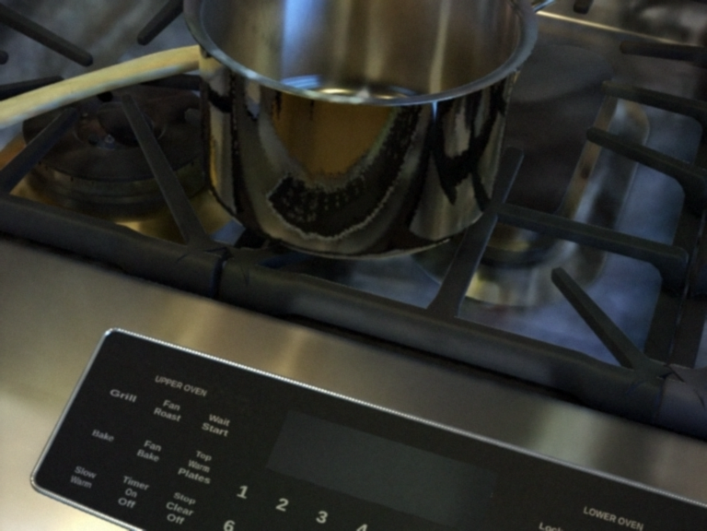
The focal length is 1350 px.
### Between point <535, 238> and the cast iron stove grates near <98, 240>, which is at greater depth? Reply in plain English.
Between point <535, 238> and the cast iron stove grates near <98, 240>, the one lying at greater depth is point <535, 238>.

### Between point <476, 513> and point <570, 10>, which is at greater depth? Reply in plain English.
Between point <476, 513> and point <570, 10>, the one lying at greater depth is point <570, 10>.

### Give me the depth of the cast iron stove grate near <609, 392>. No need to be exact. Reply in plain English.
The cast iron stove grate near <609, 392> appears at a camera distance of 62 centimeters.

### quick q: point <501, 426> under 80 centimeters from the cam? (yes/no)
yes

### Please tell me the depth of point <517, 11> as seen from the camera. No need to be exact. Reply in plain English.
The distance between the lens and point <517, 11> is 67 centimeters.

